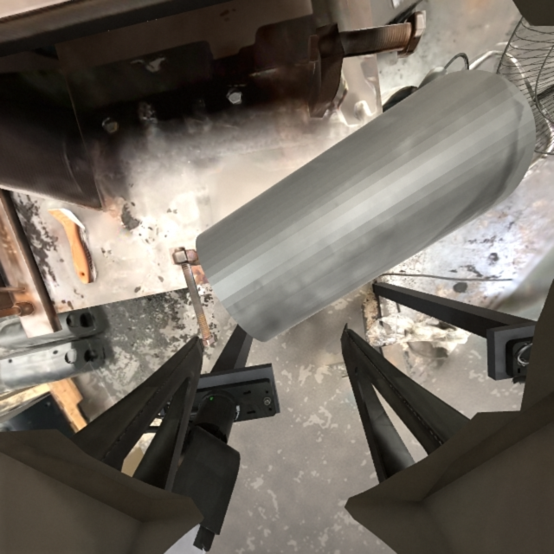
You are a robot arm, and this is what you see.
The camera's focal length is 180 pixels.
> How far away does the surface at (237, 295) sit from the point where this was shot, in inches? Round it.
Approx. 6 inches.
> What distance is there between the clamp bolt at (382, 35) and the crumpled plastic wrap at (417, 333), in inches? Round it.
Approx. 40 inches.
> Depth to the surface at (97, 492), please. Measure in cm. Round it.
Approx. 1 centimeter.
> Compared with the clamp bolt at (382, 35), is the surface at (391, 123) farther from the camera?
Nope.
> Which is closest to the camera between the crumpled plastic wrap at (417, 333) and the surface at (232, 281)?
The surface at (232, 281).
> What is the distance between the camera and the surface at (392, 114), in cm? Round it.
Approx. 17 centimeters.
